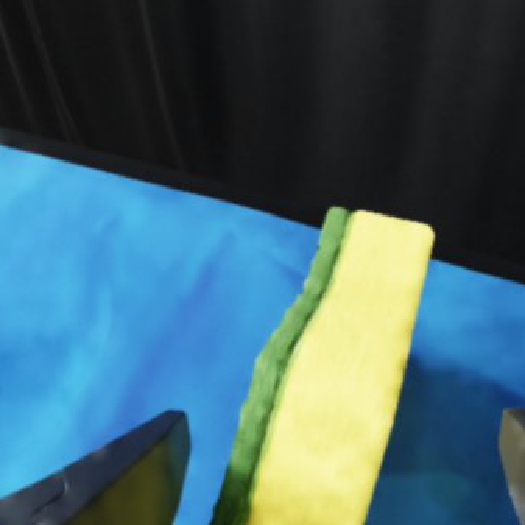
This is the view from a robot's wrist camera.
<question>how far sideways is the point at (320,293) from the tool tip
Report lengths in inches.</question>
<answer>0.2 inches left</answer>
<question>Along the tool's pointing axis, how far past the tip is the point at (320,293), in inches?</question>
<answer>about 1.1 inches</answer>
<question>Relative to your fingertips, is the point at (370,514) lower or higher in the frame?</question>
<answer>lower</answer>
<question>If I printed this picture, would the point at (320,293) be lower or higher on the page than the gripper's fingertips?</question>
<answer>higher</answer>
